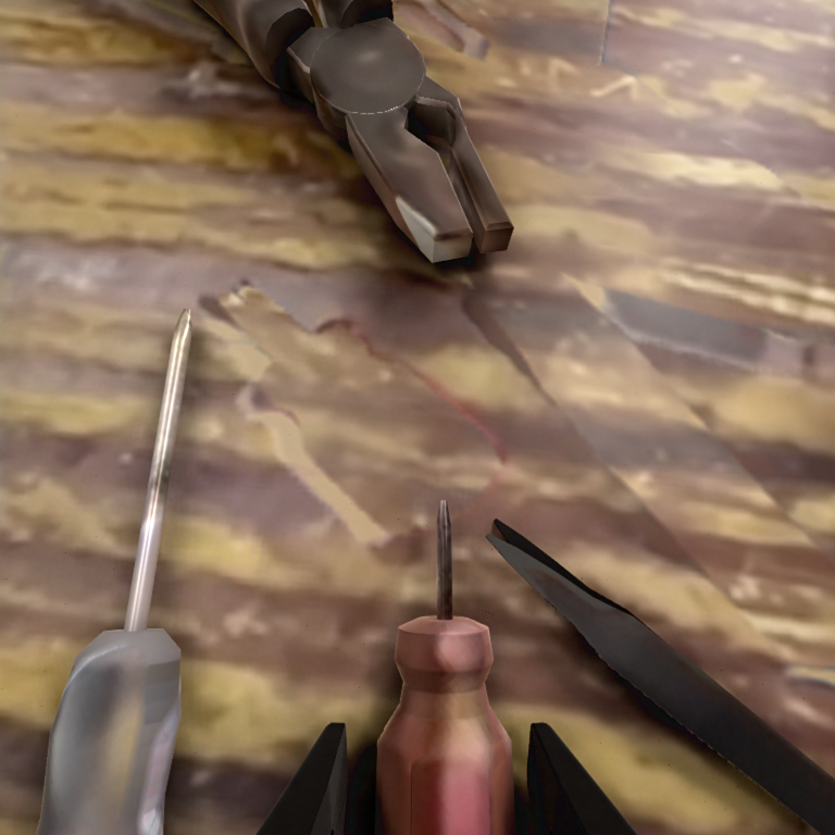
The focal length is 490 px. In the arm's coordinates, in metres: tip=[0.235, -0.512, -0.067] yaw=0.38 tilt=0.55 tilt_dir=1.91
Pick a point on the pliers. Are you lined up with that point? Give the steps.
Pliers: at (344, 69)
Going straight down, the gripper lands at: (436, 740)
Offset right in the image: about -0.022 m
Offset up in the image: about 0.150 m
Image right, in the arm's axes = (cos(yaw), sin(yaw)) = (cos(0.38), sin(0.38)) = (0.929, 0.371)
Image up, in the arm's axes = (-sin(yaw), cos(yaw)) = (-0.371, 0.929)
Move = offset right * image right + offset up * image up = -0.022 * (0.929, 0.371) + 0.150 * (-0.371, 0.929) = (-0.076, 0.131) m
New position = tip + move = (0.235, -0.512) + (-0.076, 0.131) = (0.159, -0.381) m
Distance to move = sqrt((-0.076)^2 + 0.131^2) = 0.151 m
Lined up (within 0.02 m)? 0.151 >= 0.02, so no
